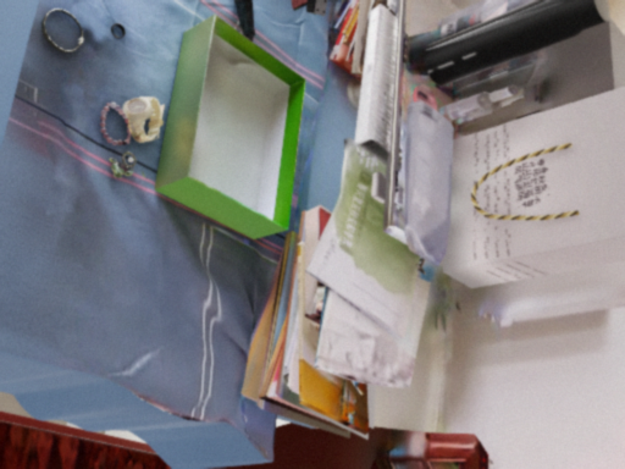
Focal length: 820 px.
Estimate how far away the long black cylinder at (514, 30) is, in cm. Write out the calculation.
Real size: about 7.1 cm
Edge pixels: (507, 11), (524, 54)
Size in pixels = sqrt((524 - 507)^2 + (54 - 11)^2) = 46 px
Distance from the camera = focal length * real size / size in pixels = 820 * 7.1 / 46 = 126.6 cm
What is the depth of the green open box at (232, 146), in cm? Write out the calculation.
Real size: about 29.4 cm
Edge pixels: (218, 222), (252, 41)
Size in pixels = sqrt((252 - 218)^2 + (222 - 41)^2) = 184 px
Distance from the camera = focal length * real size / size in pixels = 820 * 29.4 / 184 = 131.0 cm
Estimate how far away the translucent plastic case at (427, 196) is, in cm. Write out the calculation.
Real size: about 23.7 cm
Edge pixels: (425, 260), (430, 106)
Size in pixels = sqrt((430 - 425)^2 + (260 - 106)^2) = 154 px
Distance from the camera = focal length * real size / size in pixels = 820 * 23.7 / 154 = 126.2 cm
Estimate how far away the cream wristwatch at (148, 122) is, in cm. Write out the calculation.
Real size: about 6.3 cm
Edge pixels: (140, 97), (154, 140)
Size in pixels = sqrt((154 - 140)^2 + (140 - 97)^2) = 45 px
Distance from the camera = focal length * real size / size in pixels = 820 * 6.3 / 45 = 114.8 cm
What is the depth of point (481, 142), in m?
1.272
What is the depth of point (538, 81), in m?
1.257
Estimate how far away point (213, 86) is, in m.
1.295
